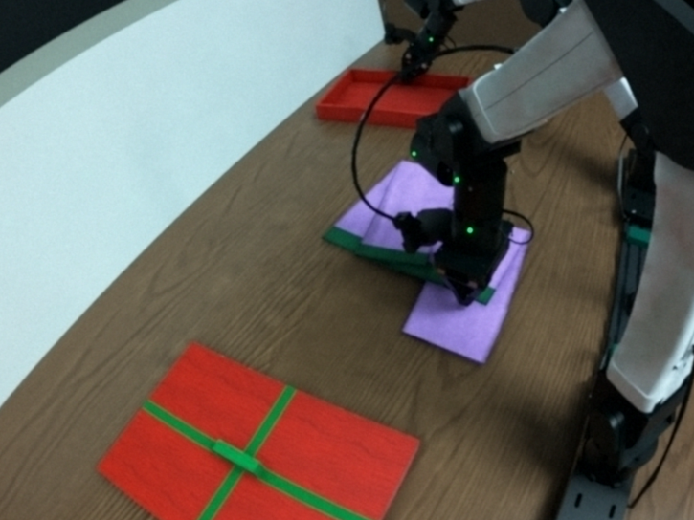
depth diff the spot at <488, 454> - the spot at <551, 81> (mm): 177
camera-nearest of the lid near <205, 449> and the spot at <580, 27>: spot at <580, 27>
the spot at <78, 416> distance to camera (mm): 539
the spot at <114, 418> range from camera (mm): 534
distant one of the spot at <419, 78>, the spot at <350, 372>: spot at <419, 78>
